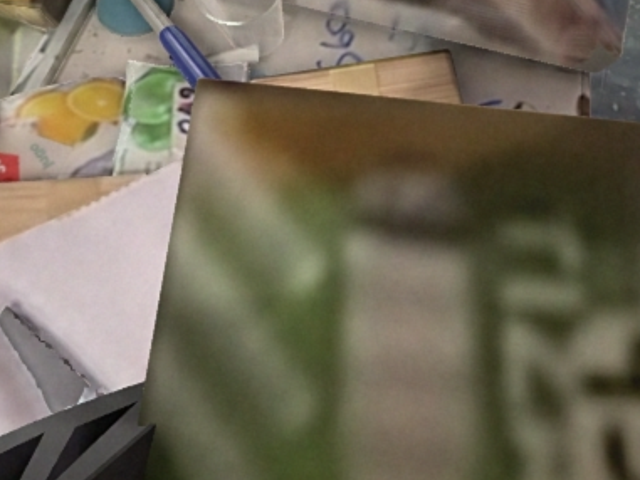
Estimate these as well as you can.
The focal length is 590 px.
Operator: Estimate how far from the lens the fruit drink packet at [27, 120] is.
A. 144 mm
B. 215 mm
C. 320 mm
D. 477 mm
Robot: C
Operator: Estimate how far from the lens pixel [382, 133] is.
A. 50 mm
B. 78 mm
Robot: B
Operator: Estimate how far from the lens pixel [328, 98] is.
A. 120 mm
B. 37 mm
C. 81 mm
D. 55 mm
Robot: C
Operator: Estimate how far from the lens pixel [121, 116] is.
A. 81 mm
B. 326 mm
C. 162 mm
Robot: B
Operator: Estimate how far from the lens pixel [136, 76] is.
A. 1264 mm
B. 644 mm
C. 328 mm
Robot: C
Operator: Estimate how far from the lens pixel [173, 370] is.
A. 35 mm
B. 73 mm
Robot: B
